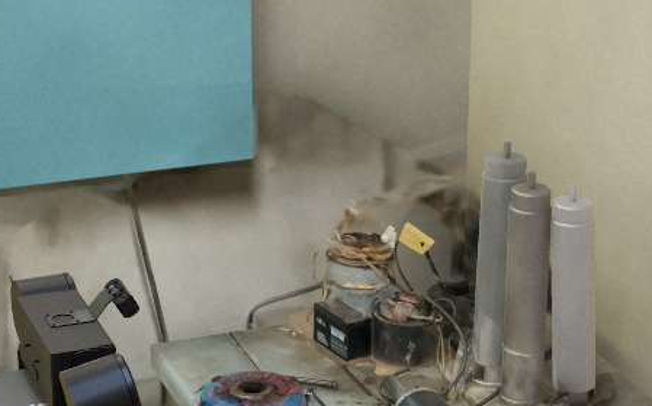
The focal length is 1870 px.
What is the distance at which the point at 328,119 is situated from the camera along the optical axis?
492.1cm

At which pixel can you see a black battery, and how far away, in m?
(328, 321), 4.254 m

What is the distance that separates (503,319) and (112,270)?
1.218 m

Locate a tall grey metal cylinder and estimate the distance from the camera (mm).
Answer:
[520, 393], 4000 mm

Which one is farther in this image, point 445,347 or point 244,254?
point 244,254

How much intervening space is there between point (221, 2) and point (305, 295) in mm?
883

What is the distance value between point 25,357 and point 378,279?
118.0 centimetres

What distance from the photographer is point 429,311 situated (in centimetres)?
424.8

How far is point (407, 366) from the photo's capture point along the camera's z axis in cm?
419.7

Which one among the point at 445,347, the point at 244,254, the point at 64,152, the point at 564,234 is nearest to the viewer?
the point at 564,234

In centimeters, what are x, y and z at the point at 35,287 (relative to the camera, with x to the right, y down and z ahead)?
(-52.7, 15.4, 338.8)

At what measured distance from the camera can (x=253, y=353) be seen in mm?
4275

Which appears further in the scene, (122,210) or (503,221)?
(122,210)

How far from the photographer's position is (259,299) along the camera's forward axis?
5019mm

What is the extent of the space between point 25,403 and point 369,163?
197.6cm

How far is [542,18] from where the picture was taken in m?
4.596

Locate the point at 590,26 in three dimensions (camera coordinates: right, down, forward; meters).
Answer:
(0.619, -0.413, 4.375)

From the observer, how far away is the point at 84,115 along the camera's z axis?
15.140 feet

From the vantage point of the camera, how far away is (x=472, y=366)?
13.550ft

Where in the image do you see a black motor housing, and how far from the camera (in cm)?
(408, 350), 418.4 cm
